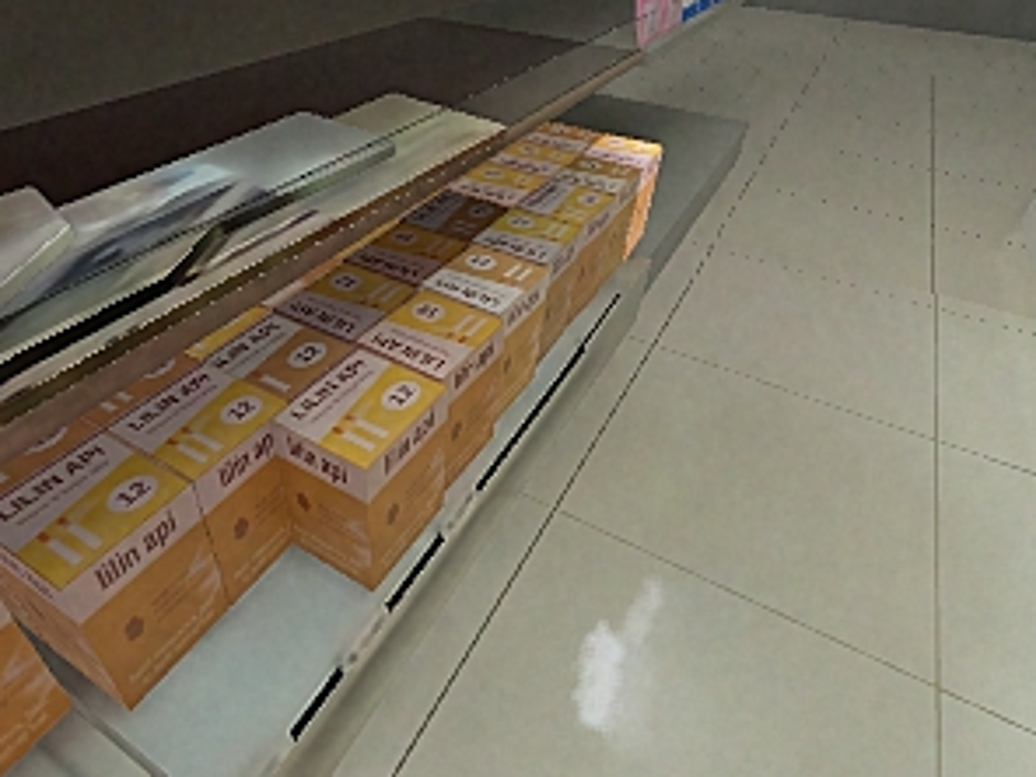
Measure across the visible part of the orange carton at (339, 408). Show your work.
Actual span ≈ 23.1 cm
Edges: (288, 318), (414, 541)
Apparent span = sqrt((414 - 288)^2 + (541 - 318)^2) = 256 px
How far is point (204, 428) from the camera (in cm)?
47.9
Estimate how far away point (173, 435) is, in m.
0.47
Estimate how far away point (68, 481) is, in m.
0.43
